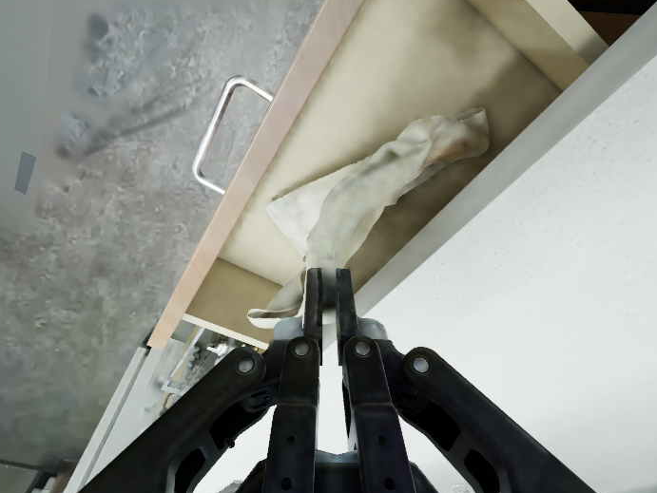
### Is pixel x=2, y=83 or is pixel x=563, y=438 the farther one from the camera?
pixel x=2, y=83

### What's the z-distance of the cloth seen at x=347, y=218 from the camera?
around 16.8cm

### between pixel x=529, y=491 and pixel x=401, y=286 which is further from camera
pixel x=401, y=286

